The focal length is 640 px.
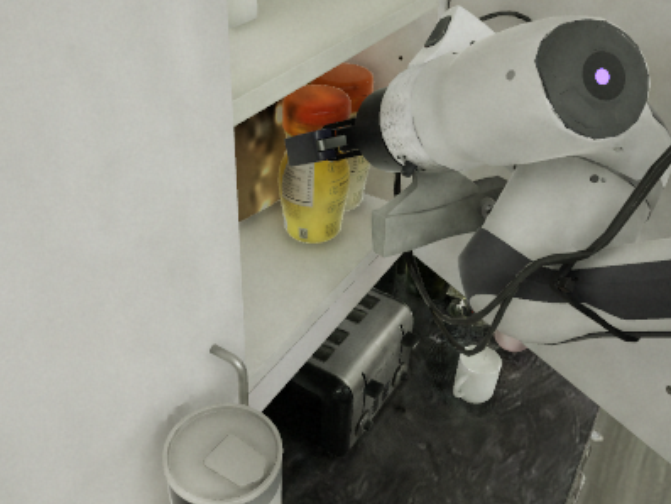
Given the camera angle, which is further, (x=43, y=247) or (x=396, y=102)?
(x=396, y=102)

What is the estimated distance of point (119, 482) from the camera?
0.43 meters

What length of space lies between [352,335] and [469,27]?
70.4cm

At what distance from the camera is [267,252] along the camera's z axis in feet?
2.47

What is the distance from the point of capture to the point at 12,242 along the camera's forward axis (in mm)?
283

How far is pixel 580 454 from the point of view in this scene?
3.869 ft

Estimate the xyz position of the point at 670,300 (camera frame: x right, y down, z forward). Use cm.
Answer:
(16.7, 2.4, 33.0)

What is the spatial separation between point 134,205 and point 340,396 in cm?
75.1

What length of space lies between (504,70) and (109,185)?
234 mm

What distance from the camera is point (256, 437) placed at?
0.42m

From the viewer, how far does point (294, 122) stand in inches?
26.61

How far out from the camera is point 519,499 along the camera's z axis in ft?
3.60

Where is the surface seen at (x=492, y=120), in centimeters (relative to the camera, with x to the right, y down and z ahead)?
(9.5, -8.0, 39.4)

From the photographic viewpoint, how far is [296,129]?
679 millimetres

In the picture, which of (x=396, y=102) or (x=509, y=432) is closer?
(x=396, y=102)

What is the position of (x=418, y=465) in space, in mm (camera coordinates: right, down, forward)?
(146, 379, 1140)

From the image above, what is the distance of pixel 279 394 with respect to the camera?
1.12 m

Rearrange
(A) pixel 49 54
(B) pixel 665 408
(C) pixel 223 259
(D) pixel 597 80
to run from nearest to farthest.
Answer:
(A) pixel 49 54
(D) pixel 597 80
(C) pixel 223 259
(B) pixel 665 408

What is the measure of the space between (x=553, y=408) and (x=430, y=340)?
278mm

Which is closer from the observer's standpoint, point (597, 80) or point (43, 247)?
point (43, 247)

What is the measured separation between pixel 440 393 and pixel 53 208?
1.08m

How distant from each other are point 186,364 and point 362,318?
2.513ft

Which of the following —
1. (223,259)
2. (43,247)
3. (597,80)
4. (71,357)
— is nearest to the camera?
(43,247)
